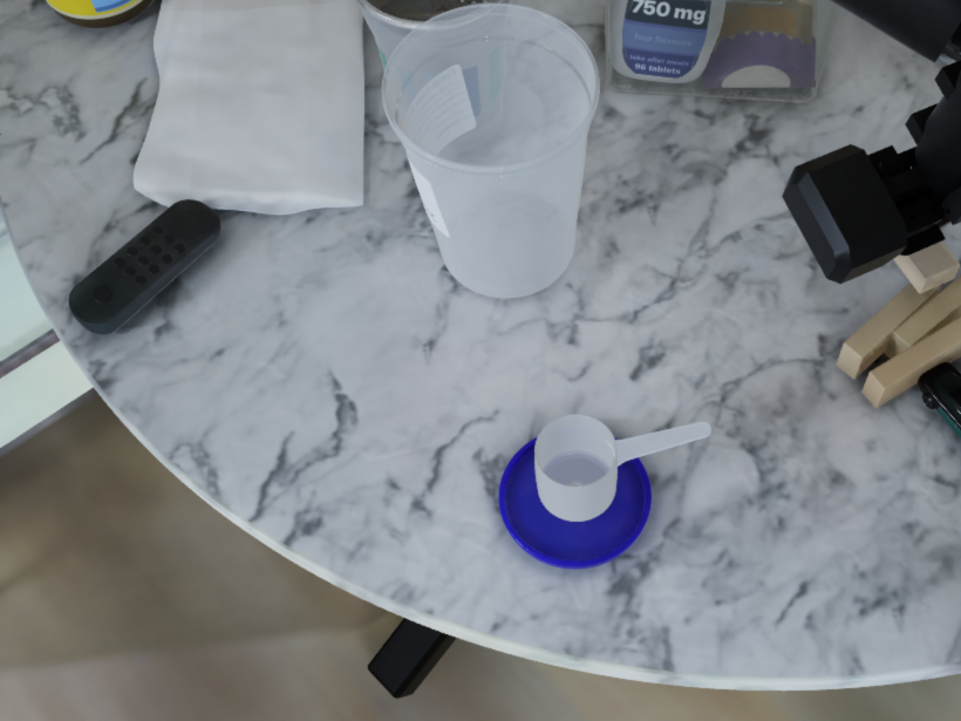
Operator: Estimate the distance between the camera and the small translucent cup.
Robot: Roughly 27.2 inches
Operator: how long is the black remote
Robot: Roughly 4.3 inches
Operator: What is the length of the translucent container at (491,121) at its widest or tallest, whichever is longer?
Robot: Roughly 6.3 inches
Operator: Do you know how wide the translucent container at (491,121) is?
Robot: Roughly 4.2 inches
